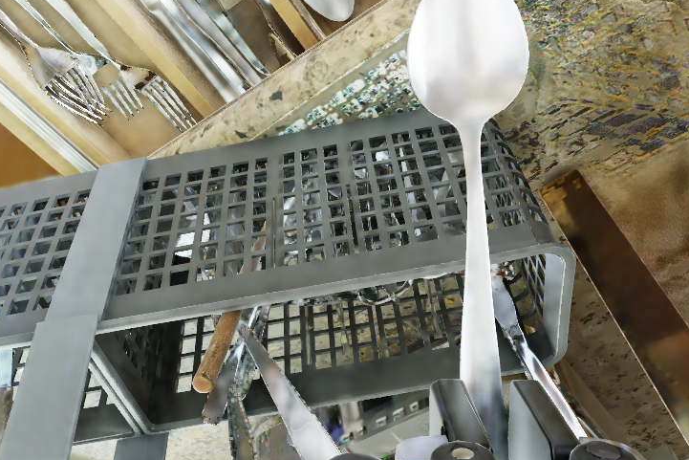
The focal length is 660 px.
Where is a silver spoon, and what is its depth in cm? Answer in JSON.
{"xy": [451, 25], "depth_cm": 19.7}
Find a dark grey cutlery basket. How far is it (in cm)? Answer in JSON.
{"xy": [101, 276], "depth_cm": 33.7}
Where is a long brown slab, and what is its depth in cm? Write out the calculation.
Position in the image: (673, 380)
Endpoints: (636, 357), (686, 322)
Apparent size = √((686 − 636)² + (357 − 322)²) = 61 px
True size ≈ 3.1 cm
Depth = focal length × true size / apparent size = 660 × 3.1 / 61 = 33.5 cm
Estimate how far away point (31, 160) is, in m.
0.77
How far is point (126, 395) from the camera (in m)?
0.35
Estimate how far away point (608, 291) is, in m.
0.38
